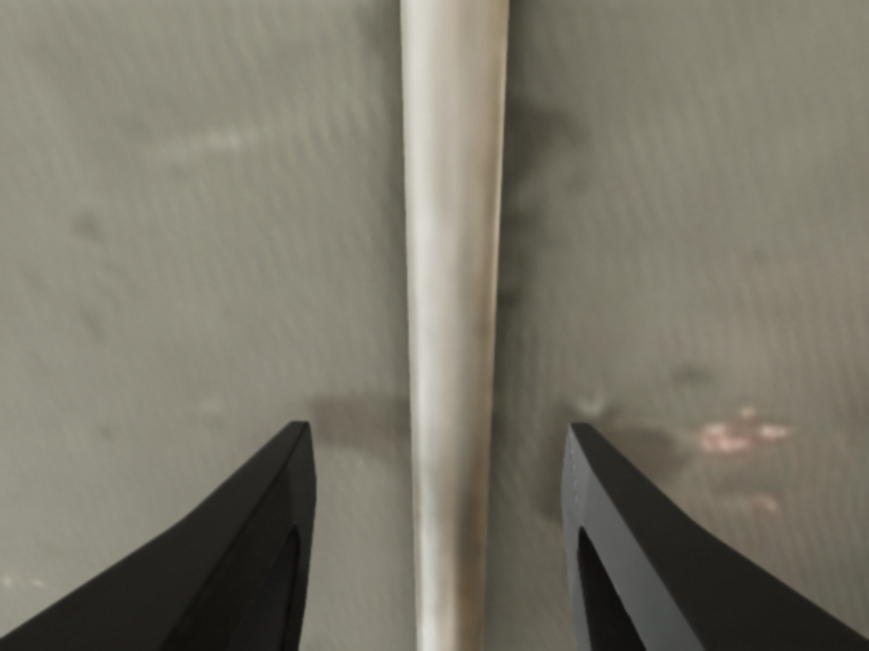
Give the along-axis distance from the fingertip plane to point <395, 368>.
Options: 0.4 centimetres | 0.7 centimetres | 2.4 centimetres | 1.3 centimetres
2.4 centimetres
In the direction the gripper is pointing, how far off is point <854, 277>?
2.4 centimetres
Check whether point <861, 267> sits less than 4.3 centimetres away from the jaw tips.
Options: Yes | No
No
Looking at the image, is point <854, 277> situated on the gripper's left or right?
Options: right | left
right
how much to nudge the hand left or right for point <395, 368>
left: 0.8 centimetres
